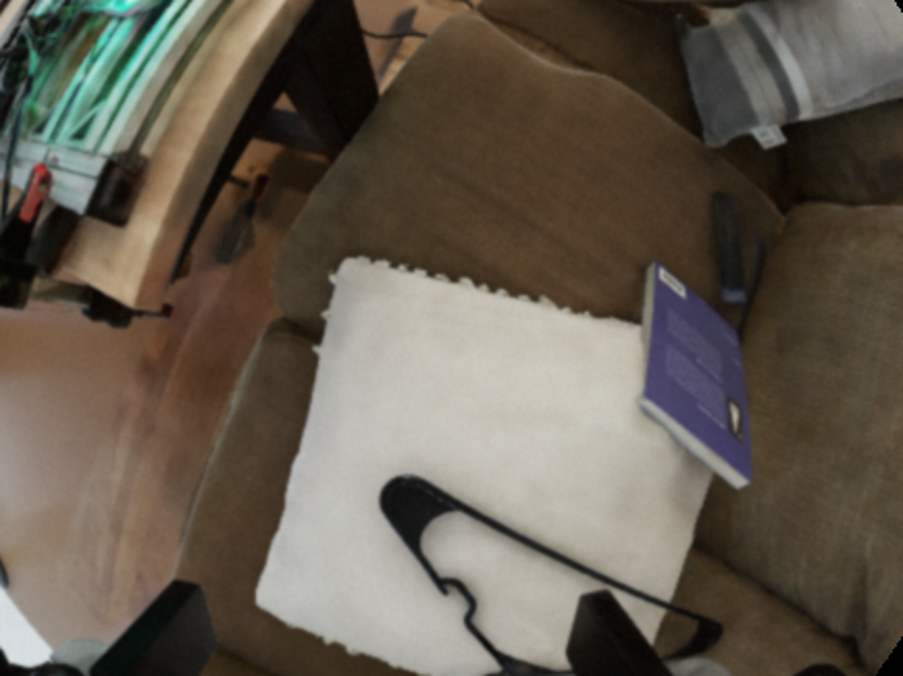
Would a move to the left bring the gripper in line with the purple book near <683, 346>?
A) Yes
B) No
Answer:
B
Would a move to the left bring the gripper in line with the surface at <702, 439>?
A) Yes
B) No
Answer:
B
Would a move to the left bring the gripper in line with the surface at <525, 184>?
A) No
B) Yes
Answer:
A
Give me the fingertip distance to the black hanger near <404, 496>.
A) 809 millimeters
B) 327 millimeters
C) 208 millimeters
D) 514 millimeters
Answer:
C
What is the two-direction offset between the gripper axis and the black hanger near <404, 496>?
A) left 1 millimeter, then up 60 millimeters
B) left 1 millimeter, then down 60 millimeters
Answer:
B
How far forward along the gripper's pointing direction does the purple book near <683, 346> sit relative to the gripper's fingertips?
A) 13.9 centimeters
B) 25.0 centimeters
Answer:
B
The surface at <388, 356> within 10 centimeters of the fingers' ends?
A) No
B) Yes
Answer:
A
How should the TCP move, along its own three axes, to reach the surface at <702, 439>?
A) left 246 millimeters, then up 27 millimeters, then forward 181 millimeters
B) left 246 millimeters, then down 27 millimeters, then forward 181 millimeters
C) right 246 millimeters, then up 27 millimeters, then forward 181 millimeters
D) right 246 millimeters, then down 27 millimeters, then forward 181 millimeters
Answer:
D
